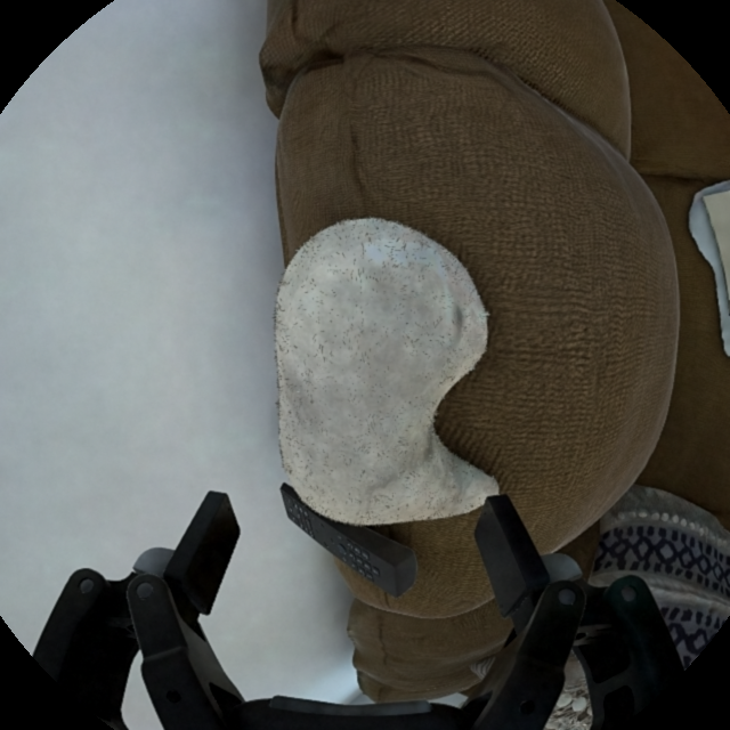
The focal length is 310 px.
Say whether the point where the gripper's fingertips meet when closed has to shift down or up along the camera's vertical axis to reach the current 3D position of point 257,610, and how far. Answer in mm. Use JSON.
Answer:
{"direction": "down", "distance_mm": 357}

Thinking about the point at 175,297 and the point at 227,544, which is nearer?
the point at 227,544

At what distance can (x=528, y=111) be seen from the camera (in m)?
0.125

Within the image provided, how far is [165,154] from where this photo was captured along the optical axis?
0.219 m

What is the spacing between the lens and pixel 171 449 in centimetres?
27.5

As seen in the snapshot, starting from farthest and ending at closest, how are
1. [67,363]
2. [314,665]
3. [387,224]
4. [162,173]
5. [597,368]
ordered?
[314,665]
[162,173]
[67,363]
[597,368]
[387,224]

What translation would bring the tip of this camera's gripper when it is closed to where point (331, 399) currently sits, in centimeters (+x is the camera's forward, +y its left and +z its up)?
(0.8, 1.0, 3.5)

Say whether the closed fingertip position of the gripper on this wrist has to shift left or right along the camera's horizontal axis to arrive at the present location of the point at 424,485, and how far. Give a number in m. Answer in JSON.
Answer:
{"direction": "right", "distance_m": 0.030}

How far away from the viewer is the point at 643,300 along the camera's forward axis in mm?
143

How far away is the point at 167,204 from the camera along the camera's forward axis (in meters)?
0.237

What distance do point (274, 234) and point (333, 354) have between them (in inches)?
11.76

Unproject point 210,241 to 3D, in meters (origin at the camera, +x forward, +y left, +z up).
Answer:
(0.282, 0.167, 0.134)

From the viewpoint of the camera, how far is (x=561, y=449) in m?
0.155

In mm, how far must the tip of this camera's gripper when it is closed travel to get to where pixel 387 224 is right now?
104

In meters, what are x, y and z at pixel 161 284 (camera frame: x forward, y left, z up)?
(0.251, 0.204, 0.080)

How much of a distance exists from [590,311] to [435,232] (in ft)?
0.322

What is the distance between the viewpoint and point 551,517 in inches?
6.94

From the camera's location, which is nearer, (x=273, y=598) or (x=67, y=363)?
(x=67, y=363)

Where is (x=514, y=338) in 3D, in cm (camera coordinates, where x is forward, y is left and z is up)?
(14.7, -7.9, 1.4)

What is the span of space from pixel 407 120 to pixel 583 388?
18.6 centimetres

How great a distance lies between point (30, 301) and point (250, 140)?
0.303 meters

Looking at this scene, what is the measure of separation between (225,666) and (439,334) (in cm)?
64.7

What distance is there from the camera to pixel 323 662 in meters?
0.505

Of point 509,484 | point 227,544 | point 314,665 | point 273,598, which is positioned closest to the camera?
point 227,544

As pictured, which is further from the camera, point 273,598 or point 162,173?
point 273,598

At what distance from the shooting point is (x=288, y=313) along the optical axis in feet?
0.352

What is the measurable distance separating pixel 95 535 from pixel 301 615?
418mm
